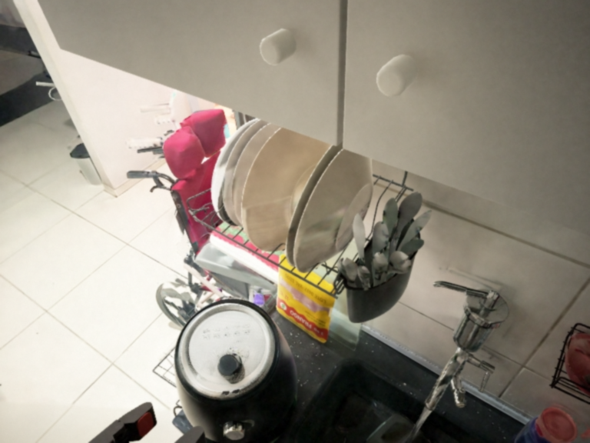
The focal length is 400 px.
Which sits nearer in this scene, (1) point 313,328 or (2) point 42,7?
(2) point 42,7

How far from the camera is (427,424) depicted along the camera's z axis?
3.342ft

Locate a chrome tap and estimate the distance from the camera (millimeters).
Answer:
(486, 315), 729 millimeters

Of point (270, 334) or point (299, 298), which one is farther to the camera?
point (299, 298)

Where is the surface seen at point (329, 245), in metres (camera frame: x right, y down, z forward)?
(0.054, 0.037, 0.613)

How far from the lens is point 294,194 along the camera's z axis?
621mm

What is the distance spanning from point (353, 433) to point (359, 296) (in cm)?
66.2

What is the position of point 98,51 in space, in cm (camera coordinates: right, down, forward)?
(-20.6, -17.7, 41.7)

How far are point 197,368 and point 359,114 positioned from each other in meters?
0.686

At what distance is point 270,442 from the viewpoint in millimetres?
950

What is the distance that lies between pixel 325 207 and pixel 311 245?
6.5 cm

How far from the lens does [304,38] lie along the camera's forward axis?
25.5 cm

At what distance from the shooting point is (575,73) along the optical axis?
180 mm

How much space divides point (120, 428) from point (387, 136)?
2.153 feet

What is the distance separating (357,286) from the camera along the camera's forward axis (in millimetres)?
653

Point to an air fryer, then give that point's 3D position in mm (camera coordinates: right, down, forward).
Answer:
[220,343], at (-155, 252, 823)

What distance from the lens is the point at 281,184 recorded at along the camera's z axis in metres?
0.601

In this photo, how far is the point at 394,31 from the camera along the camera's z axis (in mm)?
218
